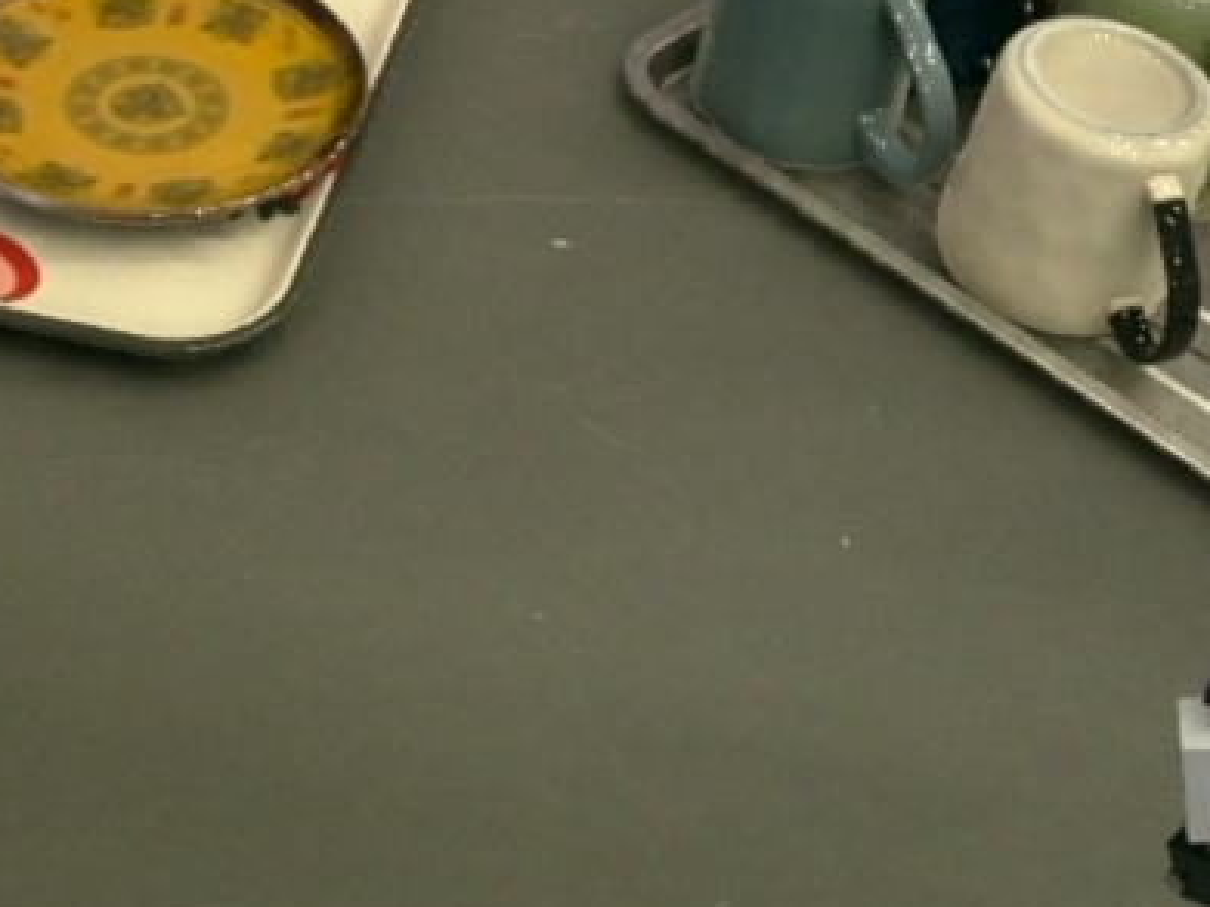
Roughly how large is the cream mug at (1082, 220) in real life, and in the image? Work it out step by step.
True size ≈ 11.7 cm
Edge pixels: (1046, 337), (1142, 31)
Apparent size = √((1142 − 1046)² + (337 − 31)²) = 321 px
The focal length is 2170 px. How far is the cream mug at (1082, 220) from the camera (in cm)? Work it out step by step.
Distance from the camera = focal length × true size / apparent size = 2170 × 11.7 / 321 = 79.1 cm
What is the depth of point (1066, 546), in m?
0.727
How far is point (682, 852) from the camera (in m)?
0.609
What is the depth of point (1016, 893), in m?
0.624
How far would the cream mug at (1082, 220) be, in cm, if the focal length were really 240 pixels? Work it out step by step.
Distance from the camera = focal length × true size / apparent size = 240 × 11.7 / 321 = 8.7 cm
